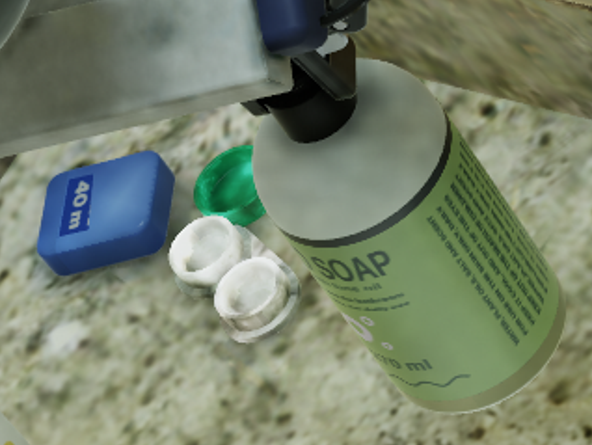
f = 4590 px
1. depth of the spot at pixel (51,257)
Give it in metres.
1.76
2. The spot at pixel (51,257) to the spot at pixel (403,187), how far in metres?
0.30
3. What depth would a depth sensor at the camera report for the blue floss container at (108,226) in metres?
1.75
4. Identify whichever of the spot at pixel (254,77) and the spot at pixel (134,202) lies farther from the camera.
spot at pixel (134,202)
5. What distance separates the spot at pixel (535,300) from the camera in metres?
1.55
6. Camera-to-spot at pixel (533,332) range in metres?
1.55
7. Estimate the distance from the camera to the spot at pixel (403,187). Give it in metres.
1.49
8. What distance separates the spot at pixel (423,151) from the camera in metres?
1.49
